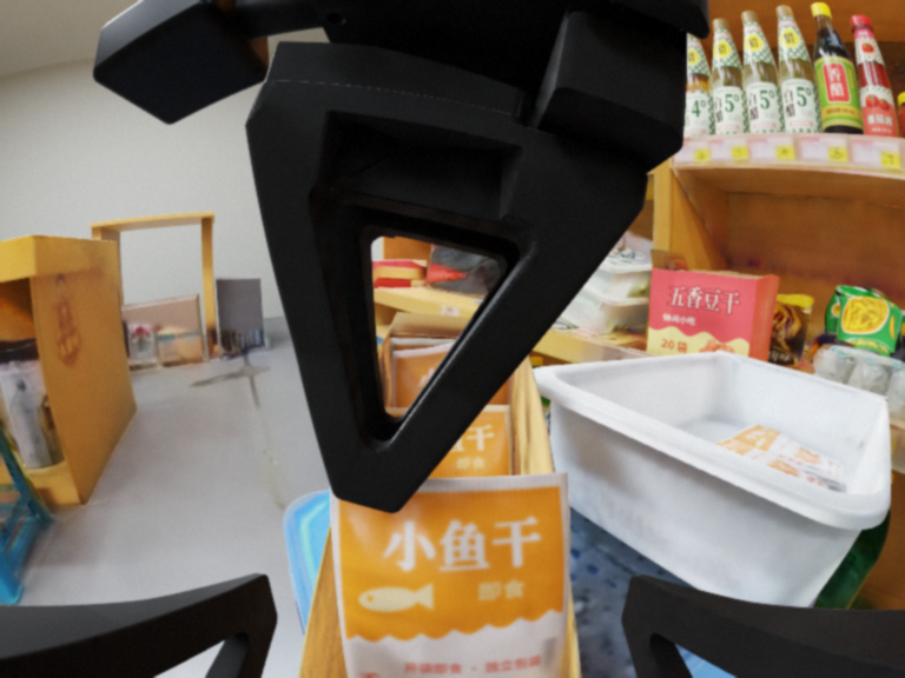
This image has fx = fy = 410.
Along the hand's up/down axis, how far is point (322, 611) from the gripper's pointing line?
21mm down
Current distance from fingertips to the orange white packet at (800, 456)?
382mm
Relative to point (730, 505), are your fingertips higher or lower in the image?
lower
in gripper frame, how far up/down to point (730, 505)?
16mm down
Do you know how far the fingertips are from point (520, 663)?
31mm
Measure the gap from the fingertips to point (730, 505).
135mm
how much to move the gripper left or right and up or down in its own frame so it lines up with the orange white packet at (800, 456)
323mm right; 59mm down
